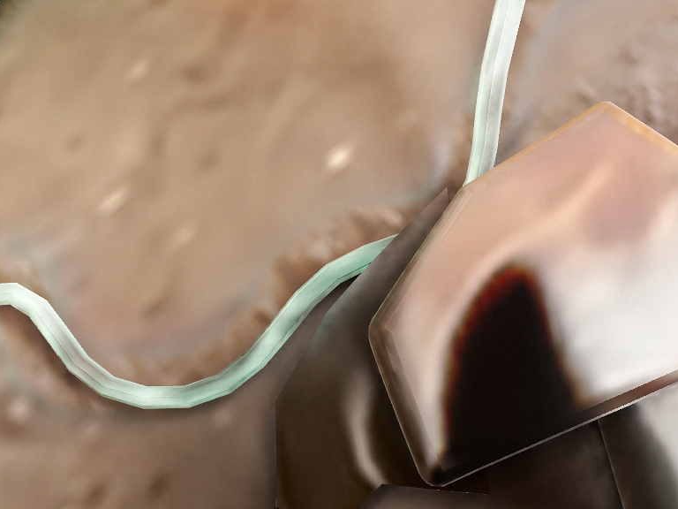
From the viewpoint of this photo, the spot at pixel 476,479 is 141 millimetres away.
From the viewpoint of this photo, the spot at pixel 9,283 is 162 millimetres away.
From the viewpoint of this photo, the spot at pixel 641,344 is 138 millimetres away.
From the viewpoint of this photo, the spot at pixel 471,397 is 135 millimetres away.
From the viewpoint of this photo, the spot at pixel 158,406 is 158 millimetres away.
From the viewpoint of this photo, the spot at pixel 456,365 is 135 millimetres away.
